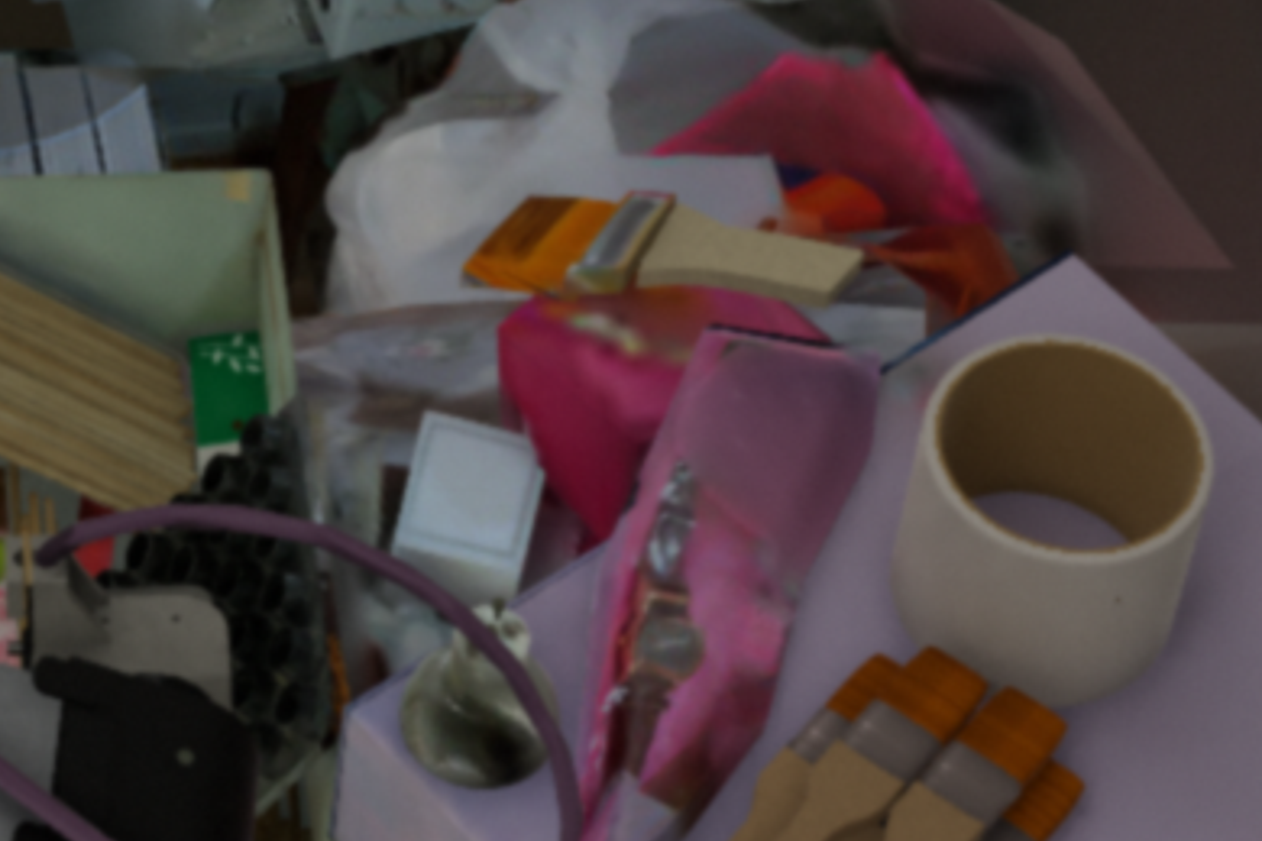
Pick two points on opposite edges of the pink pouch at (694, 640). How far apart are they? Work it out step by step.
Real size ≈ 6.0 cm
Edges: (592, 602), (779, 673)
Size in the image = sqrt((779 - 592)^2 + (673 - 602)^2) = 200 px
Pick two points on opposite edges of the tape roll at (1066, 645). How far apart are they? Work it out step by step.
Real size ≈ 8.4 cm
Edges: (909, 487), (1192, 553)
Size in the image = sqrt((1192 - 909)^2 + (553 - 487)^2) = 291 px
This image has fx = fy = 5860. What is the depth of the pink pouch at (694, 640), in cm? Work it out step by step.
Distance from the camera = focal length * real size / size in the image = 5860 * 6.0 / 200 = 175.8 cm
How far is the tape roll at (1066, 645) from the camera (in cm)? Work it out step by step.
Distance from the camera = focal length * real size / size in the image = 5860 * 8.4 / 291 = 169.2 cm
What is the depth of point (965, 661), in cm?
173.9
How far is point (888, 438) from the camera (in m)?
1.81
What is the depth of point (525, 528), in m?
1.90
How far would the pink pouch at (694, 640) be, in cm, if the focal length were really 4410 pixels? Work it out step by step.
Distance from the camera = focal length * real size / size in the image = 4410 * 6.0 / 200 = 132.3 cm
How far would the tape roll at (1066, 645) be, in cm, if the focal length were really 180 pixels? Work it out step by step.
Distance from the camera = focal length * real size / size in the image = 180 * 8.4 / 291 = 5.2 cm
